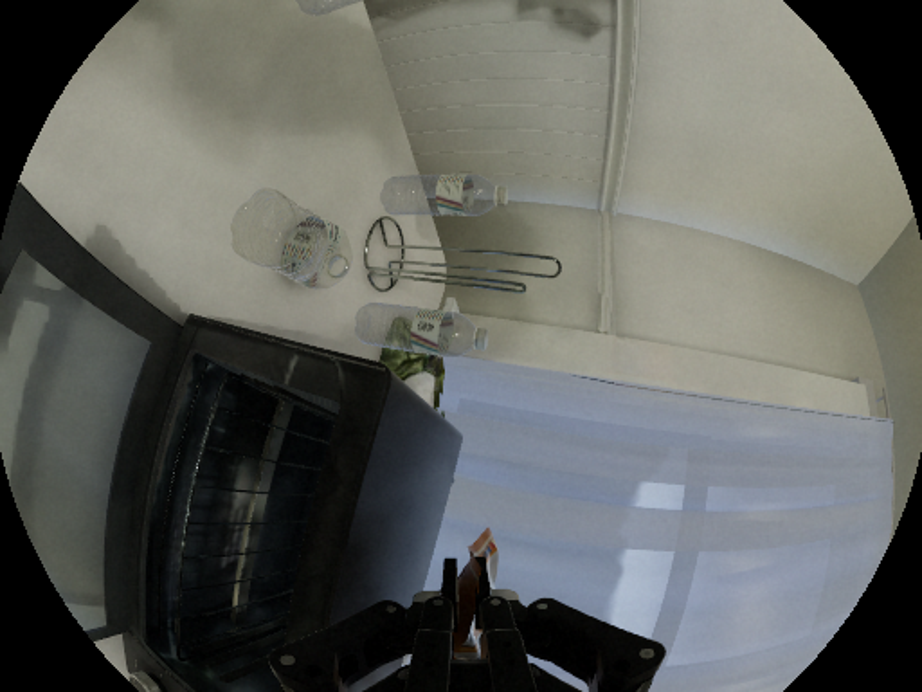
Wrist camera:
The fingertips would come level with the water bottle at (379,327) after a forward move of 11.0 inches.
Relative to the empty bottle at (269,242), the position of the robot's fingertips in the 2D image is lower.
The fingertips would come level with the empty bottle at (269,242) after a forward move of 1.5 inches.
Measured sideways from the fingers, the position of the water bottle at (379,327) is 4.6 inches left.
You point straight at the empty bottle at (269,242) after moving 5.7 inches left and 8.0 inches up.
